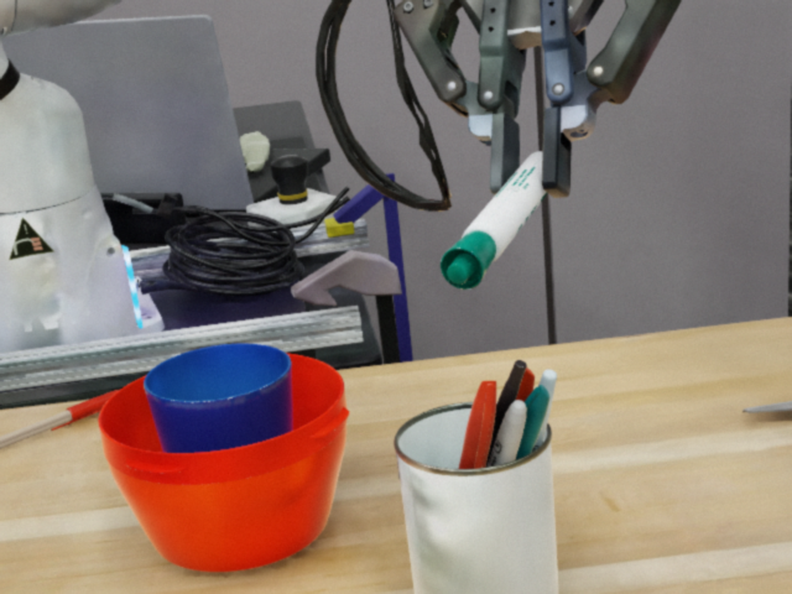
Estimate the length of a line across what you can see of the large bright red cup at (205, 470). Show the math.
True size ≈ 12.3 cm
Endpoints: (117, 485), (345, 448)
Apparent size = √((345 - 117)² + (485 - 448)²) = 231 px
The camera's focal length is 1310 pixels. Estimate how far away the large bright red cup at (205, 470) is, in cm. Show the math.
Distance = focal length · true size / apparent size = 1310 · 12.3 / 231 = 69.8 cm
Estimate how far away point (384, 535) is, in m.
0.735
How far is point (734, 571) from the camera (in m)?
0.666
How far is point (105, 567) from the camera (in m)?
0.732
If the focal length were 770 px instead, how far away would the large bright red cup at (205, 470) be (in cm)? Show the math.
Distance = focal length · true size / apparent size = 770 · 12.3 / 231 = 41.0 cm
